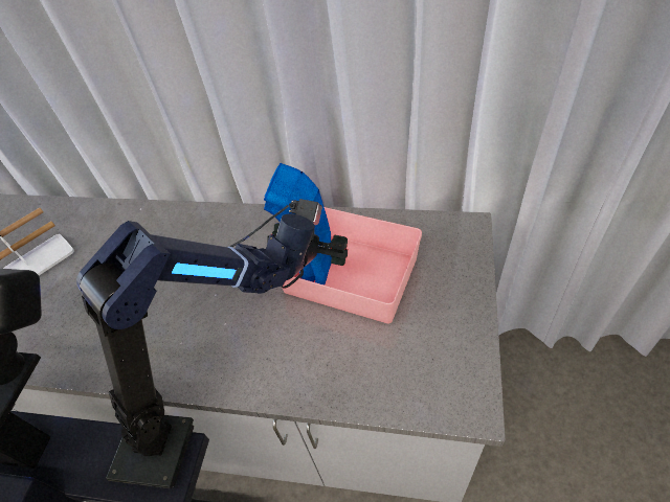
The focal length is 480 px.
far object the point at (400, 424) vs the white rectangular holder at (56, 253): The white rectangular holder at (56, 253)
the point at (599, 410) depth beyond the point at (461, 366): 0.685 m
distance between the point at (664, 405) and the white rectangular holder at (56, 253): 2.097 m
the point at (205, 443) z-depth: 0.908 m
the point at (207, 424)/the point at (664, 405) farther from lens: The point at (664, 405)
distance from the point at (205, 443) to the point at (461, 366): 0.554 m
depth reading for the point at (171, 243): 0.667 m
